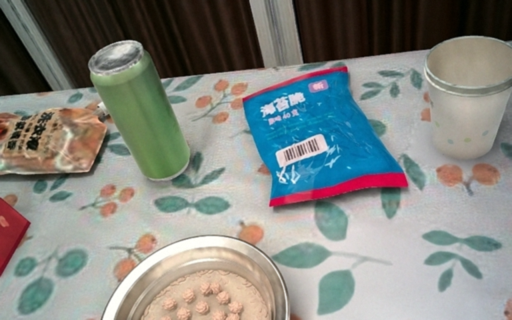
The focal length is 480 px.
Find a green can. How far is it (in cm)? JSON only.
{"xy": [125, 62], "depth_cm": 40.6}
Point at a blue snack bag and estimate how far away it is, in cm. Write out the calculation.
Pixel: (296, 135)
Opposite edges: (260, 155), (371, 126)
Span in pixels = √((371 - 260)² + (155 - 126)²) = 115 px
Actual span ≈ 11.0 cm
Distance from the camera = focal length · actual span / span in pixels = 480 · 11.0 / 115 = 45.9 cm
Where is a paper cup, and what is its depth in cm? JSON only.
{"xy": [455, 61], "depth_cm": 42.3}
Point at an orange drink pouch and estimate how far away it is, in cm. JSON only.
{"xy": [55, 137], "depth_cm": 53.2}
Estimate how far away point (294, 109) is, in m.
0.480
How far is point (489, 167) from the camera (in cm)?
41.6
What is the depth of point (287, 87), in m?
0.518
